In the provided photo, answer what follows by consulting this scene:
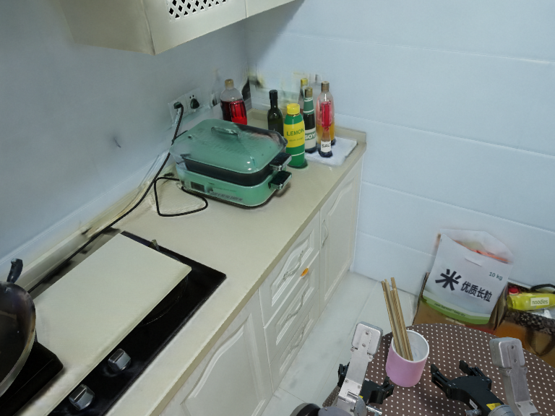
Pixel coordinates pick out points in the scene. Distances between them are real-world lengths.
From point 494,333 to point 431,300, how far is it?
28.1 cm

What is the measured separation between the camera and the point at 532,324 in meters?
1.512

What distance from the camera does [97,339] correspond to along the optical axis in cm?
86.8

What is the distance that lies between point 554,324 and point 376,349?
1.273 metres

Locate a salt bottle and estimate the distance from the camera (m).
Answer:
(326, 138), 1.529 m

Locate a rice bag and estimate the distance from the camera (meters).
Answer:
(465, 266), 1.526 meters

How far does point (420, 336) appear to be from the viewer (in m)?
0.893

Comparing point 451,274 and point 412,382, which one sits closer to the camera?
point 412,382

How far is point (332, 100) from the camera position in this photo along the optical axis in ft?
5.037

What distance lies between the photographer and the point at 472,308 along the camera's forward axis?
159.3cm

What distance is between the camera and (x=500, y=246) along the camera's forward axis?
60.29 inches

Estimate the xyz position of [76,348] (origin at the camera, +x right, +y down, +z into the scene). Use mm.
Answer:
(-445, 312, 855)

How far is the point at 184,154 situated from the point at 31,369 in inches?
30.17

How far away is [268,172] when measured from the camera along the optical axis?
4.259 ft

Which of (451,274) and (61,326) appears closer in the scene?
(61,326)

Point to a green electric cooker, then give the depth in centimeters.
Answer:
(221, 155), 125.2 centimeters

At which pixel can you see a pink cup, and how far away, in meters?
(396, 369), 0.887 meters

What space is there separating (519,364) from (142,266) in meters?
0.868

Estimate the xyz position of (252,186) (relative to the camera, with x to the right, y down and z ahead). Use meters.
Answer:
(-0.082, -0.070, 1.259)

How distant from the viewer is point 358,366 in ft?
2.034

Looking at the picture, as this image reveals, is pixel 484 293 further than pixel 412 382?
Yes

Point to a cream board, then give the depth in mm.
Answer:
[76,326], 902 mm
